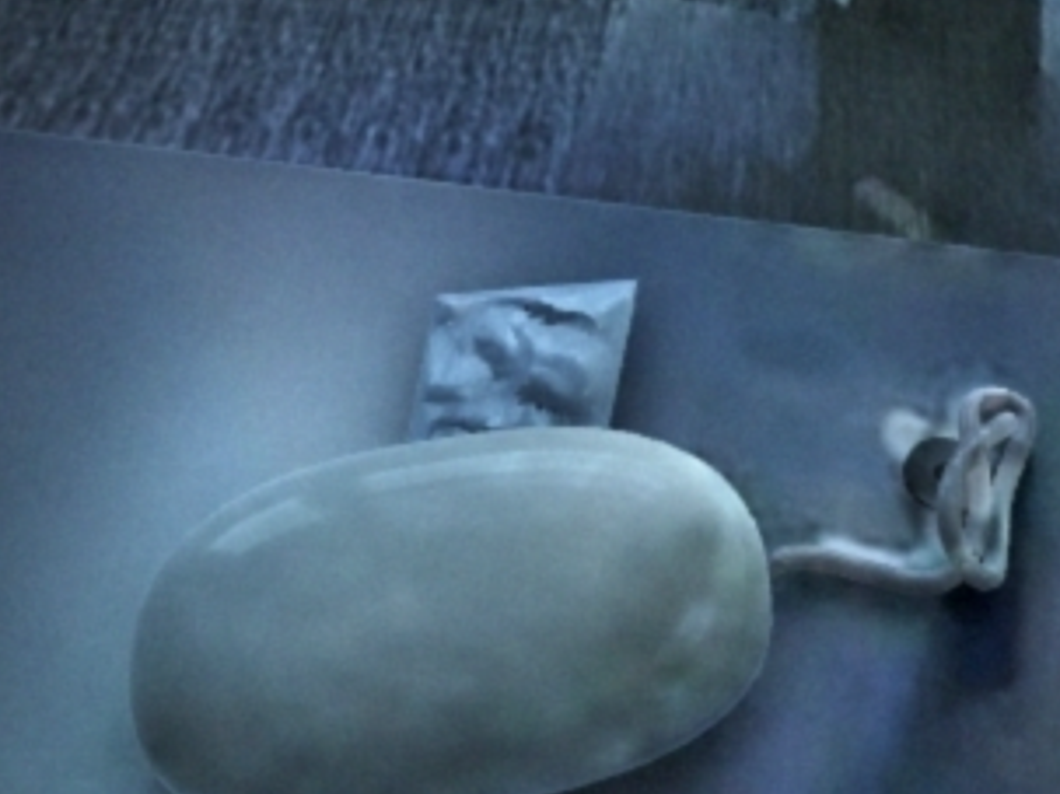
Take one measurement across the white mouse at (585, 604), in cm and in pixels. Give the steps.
Actual size ≈ 12.6 cm
Endpoints: (129, 680), (1006, 534)
Size in pixels = sqrt((1006 - 129)^2 + (680 - 534)^2) = 889 px
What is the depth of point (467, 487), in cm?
14.4
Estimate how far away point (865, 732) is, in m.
0.162
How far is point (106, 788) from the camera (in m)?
0.152
